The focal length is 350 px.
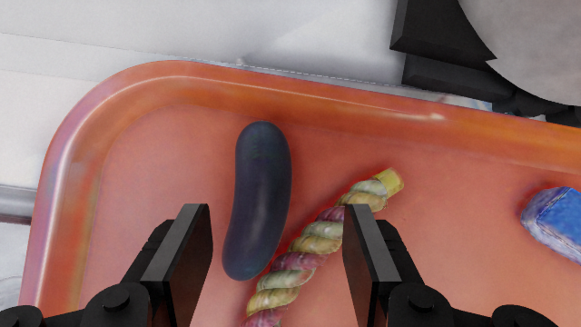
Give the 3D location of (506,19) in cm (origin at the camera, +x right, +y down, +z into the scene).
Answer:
(9.3, -6.2, 14.9)

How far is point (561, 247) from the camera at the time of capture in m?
0.174

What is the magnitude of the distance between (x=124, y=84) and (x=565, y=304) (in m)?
0.245

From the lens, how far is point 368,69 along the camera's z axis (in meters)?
0.192

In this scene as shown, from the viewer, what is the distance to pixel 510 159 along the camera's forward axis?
7.16 inches

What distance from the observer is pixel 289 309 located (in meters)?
0.169

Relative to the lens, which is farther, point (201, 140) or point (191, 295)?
point (201, 140)

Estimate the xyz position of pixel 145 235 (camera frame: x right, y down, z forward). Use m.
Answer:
(-0.069, 0.034, 0.165)

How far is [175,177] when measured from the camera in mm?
168

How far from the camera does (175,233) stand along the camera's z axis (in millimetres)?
93

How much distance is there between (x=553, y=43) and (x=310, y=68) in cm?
10.8

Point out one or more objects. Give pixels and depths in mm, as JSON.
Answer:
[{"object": "dark curved cylinder", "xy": [254, 252], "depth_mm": 144}]

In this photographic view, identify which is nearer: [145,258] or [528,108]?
[145,258]

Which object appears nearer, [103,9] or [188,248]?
[188,248]

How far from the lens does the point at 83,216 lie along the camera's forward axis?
0.160 m

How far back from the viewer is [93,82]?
0.570 ft

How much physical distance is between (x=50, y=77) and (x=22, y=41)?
0.95 inches
